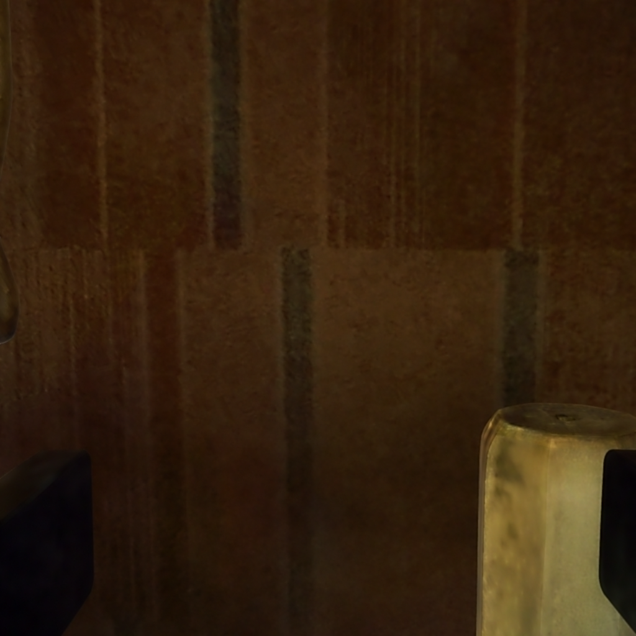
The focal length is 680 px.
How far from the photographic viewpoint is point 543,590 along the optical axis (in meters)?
0.132

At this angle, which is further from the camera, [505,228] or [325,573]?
[325,573]

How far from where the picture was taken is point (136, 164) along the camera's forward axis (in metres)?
1.023

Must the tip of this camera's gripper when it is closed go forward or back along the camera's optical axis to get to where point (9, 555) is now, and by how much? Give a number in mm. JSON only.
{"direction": "back", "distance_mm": 36}

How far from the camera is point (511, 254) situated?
3.030 feet

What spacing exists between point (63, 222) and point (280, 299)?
36.4 centimetres

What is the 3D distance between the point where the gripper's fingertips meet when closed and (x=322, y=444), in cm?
91.3

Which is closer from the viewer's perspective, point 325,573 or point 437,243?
point 437,243

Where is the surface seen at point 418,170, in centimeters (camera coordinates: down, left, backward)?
(-20.2, -13.7, -93.7)

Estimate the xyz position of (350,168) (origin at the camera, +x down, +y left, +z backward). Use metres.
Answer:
(-0.210, -0.046, -0.956)

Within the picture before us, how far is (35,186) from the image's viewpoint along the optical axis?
41.78 inches

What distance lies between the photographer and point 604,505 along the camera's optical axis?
99 millimetres

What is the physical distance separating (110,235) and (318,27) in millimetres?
432

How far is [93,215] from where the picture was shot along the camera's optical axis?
1046 mm

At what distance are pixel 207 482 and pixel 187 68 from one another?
2.028 ft

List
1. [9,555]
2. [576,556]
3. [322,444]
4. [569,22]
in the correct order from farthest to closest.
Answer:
[322,444] → [569,22] → [576,556] → [9,555]

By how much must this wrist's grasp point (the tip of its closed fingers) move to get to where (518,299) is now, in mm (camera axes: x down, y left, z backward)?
(-54, -268, -818)

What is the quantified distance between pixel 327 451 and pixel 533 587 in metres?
0.887

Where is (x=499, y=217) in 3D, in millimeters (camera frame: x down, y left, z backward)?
(-135, -244, -922)

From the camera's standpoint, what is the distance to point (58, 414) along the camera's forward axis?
1.096 m

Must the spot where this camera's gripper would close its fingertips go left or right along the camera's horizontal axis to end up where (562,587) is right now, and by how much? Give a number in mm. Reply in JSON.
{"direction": "right", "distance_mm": 43}

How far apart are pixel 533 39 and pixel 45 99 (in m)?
0.712

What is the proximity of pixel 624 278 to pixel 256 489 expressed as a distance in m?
0.601

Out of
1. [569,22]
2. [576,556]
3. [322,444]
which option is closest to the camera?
[576,556]

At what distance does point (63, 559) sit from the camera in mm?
89

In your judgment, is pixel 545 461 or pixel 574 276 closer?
pixel 545 461

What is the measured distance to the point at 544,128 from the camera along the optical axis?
89.8 centimetres
